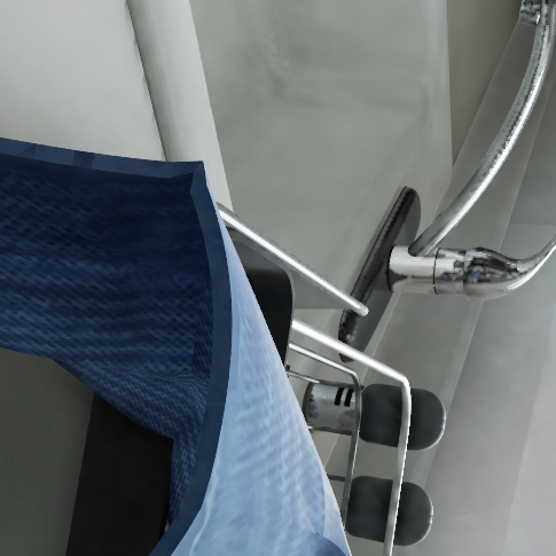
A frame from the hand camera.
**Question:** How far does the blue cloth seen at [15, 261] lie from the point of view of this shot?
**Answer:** Close to 0.142 m.

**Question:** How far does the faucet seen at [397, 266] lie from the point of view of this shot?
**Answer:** Close to 0.849 m.

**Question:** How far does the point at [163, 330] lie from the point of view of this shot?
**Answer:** Close to 0.161 m.

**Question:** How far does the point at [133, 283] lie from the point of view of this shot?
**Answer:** Close to 0.146 m.

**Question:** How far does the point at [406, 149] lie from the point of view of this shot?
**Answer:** Close to 0.958 m.

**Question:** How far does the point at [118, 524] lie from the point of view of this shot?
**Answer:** Close to 0.237 m.

